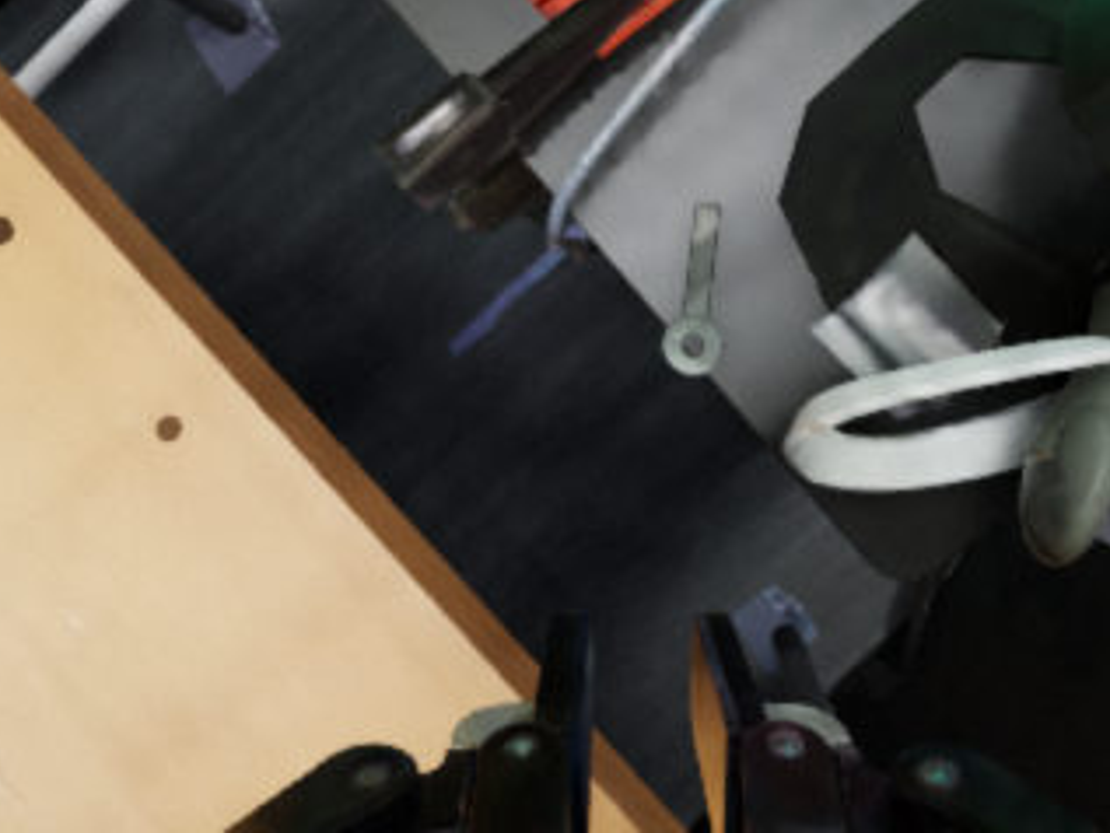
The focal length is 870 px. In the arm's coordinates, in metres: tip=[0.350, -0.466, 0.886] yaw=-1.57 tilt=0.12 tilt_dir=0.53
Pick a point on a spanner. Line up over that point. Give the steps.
Spanner: pixel (688, 365)
Spot straight below the gripper: (666, 350)
Gap right in the image ≈ 0.011 m
Gap up in the image ≈ 0.046 m
Image right, in the arm's axes = (cos(yaw), sin(yaw)) = (cos(-1.57), sin(-1.57)) = (0.001, -1.000)
Image up, in the arm's axes = (-sin(yaw), cos(yaw)) = (1.000, 0.001)
Move = gap right × image right + gap up × image up = 0.011 × (0.001, -1.000) + 0.046 × (1.000, 0.001) = (0.046, -0.011) m
Target = tip + move = (0.350, -0.466) + (0.046, -0.011) = (0.396, -0.477) m
Distance to move = √(0.046² + (-0.011)²) = 0.047 m
Lined up to begin with (within 0.02 m)? 0.047 ≥ 0.02, so no
